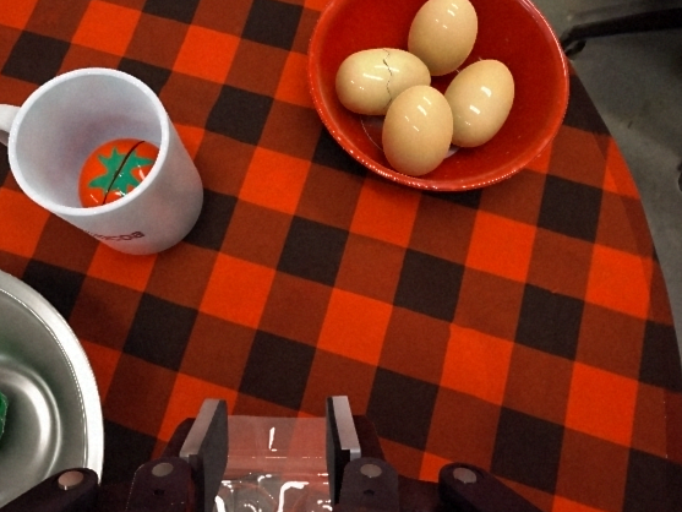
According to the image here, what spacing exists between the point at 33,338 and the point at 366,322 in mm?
209

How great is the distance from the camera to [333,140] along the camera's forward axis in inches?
13.64

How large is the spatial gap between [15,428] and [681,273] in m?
1.282

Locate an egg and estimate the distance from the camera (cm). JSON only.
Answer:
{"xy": [419, 145], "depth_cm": 29.9}

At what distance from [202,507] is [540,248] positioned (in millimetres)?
289

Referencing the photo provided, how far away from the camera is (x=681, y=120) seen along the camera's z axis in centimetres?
122.1

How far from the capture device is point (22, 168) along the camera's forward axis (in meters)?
0.230

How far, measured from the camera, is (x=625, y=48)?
1247 millimetres

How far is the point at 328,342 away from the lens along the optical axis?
320 millimetres

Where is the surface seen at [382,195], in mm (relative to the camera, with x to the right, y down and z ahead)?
(29, -43, 342)

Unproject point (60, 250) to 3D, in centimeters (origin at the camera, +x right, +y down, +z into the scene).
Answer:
(-19.1, -0.4, 31.4)

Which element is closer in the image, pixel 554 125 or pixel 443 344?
pixel 554 125

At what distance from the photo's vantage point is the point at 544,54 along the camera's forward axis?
1.048 ft

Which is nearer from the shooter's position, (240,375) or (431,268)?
(240,375)

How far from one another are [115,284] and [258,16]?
8.96 inches

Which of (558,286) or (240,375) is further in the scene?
(558,286)

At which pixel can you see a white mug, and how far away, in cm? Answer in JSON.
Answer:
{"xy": [31, 135], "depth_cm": 24.1}

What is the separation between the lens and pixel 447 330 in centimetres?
32.9

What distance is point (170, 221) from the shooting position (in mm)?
283
